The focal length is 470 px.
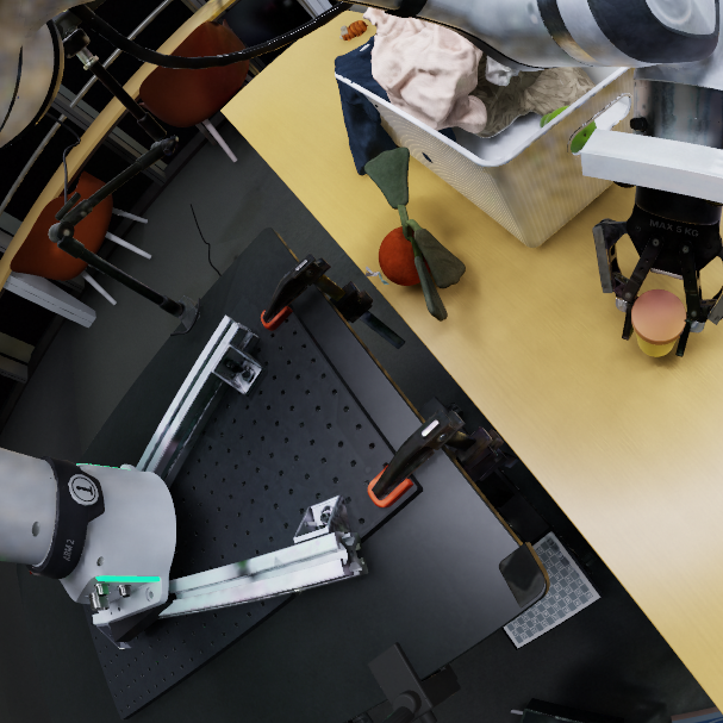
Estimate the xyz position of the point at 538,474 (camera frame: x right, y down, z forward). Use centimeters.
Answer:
(17.5, 11.3, 43.7)

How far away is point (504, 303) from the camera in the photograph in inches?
20.56

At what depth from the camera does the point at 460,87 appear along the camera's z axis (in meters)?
0.468

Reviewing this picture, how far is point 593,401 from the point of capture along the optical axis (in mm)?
431

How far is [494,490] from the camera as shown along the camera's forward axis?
0.926 metres

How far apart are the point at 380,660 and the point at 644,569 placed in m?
0.257

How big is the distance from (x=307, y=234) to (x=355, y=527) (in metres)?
1.678

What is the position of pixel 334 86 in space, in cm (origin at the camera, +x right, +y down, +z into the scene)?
(-6.9, -59.3, 90.1)

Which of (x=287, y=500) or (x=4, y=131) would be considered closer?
(x=4, y=131)

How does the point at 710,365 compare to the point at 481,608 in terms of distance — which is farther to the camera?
the point at 710,365

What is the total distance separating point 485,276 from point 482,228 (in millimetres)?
74

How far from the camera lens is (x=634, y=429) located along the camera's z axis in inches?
15.74

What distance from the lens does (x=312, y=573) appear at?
0.382 metres

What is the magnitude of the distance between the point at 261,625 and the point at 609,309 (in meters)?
0.510

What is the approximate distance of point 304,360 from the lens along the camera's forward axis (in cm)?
52.5

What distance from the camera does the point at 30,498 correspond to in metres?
0.347

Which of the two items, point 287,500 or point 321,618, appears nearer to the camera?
point 321,618
